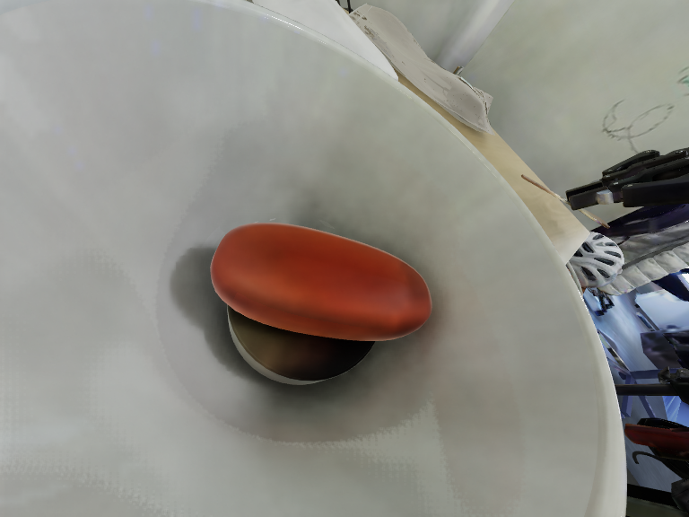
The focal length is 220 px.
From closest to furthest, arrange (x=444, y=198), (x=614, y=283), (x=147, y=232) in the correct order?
(x=147, y=232), (x=444, y=198), (x=614, y=283)

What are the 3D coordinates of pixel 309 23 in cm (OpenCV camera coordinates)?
(-3.3, -21.9, 20.4)

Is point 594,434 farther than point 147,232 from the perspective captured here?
No

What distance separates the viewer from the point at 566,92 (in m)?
0.636

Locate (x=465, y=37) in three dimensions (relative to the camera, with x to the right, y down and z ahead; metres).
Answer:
(0.449, -0.822, 0.815)

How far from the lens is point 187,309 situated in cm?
8.1

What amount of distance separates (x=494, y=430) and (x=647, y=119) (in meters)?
0.962

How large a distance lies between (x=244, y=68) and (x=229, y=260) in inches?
2.18

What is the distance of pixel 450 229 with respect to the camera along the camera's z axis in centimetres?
9.5

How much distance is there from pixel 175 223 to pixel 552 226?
56.2 centimetres

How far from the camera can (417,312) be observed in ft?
0.269

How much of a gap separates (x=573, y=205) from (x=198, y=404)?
47.7 centimetres

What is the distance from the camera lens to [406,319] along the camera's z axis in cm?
8.0

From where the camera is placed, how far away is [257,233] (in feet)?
0.238

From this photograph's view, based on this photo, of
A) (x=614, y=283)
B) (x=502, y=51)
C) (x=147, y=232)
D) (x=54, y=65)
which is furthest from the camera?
(x=614, y=283)

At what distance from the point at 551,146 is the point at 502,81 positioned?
27.5 cm

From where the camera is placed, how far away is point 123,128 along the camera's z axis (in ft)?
0.151

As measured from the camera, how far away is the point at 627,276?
4.257 feet

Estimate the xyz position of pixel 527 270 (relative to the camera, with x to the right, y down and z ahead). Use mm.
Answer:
(58, 4, 69)

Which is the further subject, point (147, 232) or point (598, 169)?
point (598, 169)

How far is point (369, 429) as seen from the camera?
6.8 centimetres

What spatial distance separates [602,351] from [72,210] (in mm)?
106

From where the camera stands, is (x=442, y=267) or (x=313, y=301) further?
(x=442, y=267)
